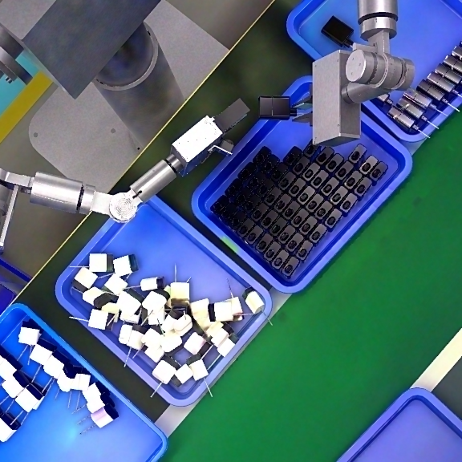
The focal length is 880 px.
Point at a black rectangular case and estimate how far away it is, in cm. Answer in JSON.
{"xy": [281, 103], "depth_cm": 163.0}
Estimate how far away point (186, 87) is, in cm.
233.4
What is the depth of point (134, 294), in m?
1.864
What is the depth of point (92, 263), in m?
1.908
